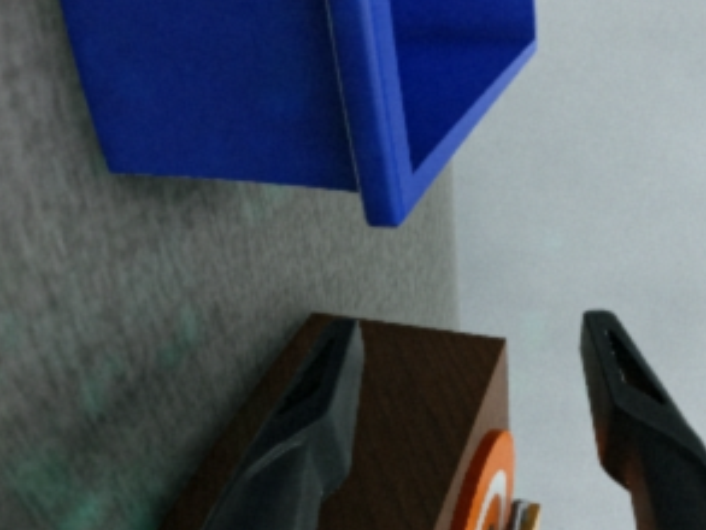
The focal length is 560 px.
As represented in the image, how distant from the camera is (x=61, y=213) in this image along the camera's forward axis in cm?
9.5

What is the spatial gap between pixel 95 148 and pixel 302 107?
51mm

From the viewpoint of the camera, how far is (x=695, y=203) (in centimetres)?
50.7

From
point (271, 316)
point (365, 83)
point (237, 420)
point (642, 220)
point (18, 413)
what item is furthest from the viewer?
point (642, 220)

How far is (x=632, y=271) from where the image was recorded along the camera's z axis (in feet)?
1.870

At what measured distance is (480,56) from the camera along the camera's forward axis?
0.442 ft

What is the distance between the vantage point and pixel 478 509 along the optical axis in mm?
116

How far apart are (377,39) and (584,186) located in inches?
21.73

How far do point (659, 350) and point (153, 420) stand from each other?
0.634 metres

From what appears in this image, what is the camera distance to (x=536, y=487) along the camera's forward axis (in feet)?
2.539

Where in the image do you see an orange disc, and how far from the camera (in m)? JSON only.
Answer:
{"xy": [485, 478], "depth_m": 0.120}

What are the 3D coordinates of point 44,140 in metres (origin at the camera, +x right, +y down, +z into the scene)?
(-0.056, -0.023, 0.090)

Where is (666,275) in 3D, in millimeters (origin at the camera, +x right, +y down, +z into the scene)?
(345, 6, 554)

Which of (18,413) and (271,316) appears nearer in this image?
(18,413)

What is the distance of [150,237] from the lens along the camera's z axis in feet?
0.380

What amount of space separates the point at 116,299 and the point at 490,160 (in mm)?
530

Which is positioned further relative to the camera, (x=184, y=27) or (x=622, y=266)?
(x=622, y=266)

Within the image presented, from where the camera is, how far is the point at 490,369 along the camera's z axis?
13.3cm
